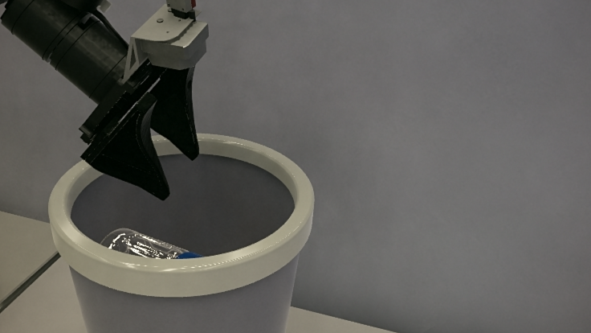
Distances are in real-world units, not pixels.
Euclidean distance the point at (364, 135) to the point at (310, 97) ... 3.2in.
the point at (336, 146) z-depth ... 33.4in.
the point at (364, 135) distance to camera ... 32.7in.
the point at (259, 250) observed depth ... 23.0in.
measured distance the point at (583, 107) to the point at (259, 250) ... 15.6in.
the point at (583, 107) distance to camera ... 28.8in.
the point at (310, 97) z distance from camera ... 32.7in.
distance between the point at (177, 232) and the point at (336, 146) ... 8.7in.
